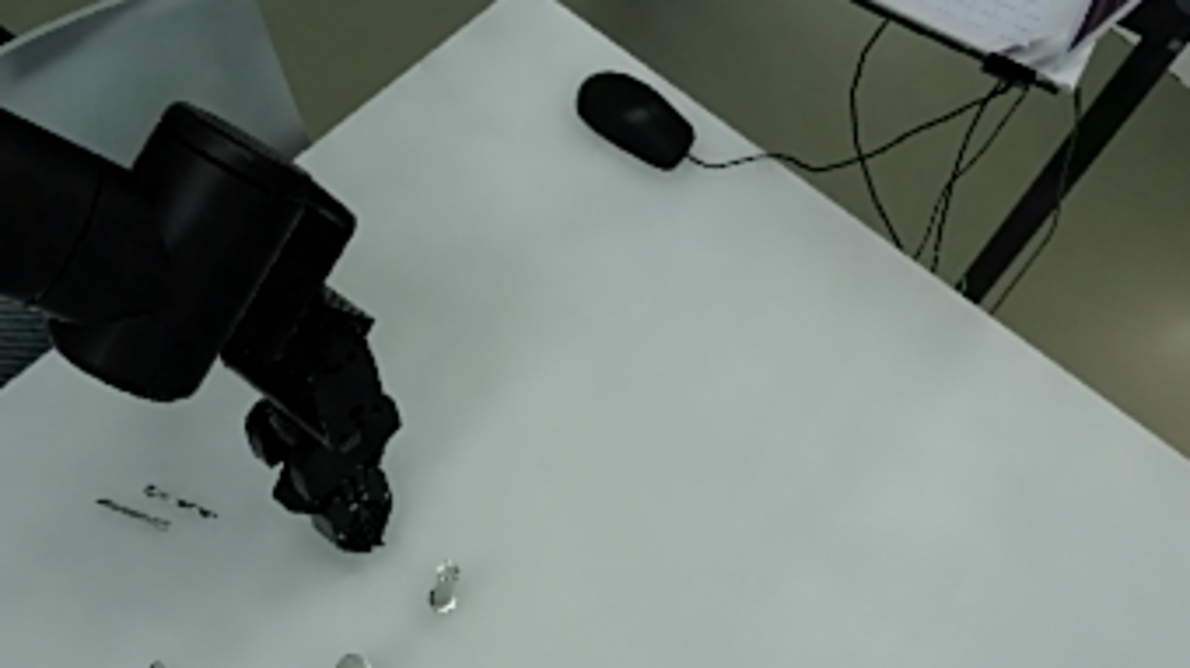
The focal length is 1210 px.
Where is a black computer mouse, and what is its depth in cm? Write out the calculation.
Location: (656, 124)
Edge pixels: (581, 86), (689, 148)
Span in pixels = sqrt((689 - 581)^2 + (148 - 86)^2) = 125 px
True span: about 11.1 cm
Depth = focal length * true span / span in pixels = 1210 * 11.1 / 125 = 107.4 cm
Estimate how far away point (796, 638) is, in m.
0.907
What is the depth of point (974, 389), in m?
1.048
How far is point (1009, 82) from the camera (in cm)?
98.0
